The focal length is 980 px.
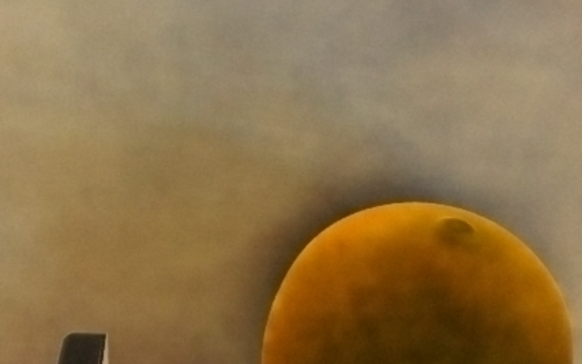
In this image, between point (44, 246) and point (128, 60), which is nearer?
point (128, 60)

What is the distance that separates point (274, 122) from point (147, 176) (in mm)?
26

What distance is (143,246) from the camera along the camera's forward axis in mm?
194

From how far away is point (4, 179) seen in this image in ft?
0.602

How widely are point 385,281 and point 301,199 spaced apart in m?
0.038

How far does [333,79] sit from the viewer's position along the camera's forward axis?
17.8cm

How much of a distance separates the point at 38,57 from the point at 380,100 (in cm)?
6.2

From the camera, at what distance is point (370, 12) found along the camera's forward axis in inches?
6.75

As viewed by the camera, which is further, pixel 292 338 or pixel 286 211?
pixel 286 211

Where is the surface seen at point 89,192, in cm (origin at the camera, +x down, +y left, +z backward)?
(0.2, 3.9, -18.7)

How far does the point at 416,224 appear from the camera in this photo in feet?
0.541

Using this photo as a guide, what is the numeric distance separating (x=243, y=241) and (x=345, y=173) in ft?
0.082

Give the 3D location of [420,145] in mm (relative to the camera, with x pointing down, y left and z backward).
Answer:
(-7, -24, -187)

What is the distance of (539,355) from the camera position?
0.158m

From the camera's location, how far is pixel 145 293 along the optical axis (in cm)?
20.1

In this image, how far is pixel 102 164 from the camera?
0.183m
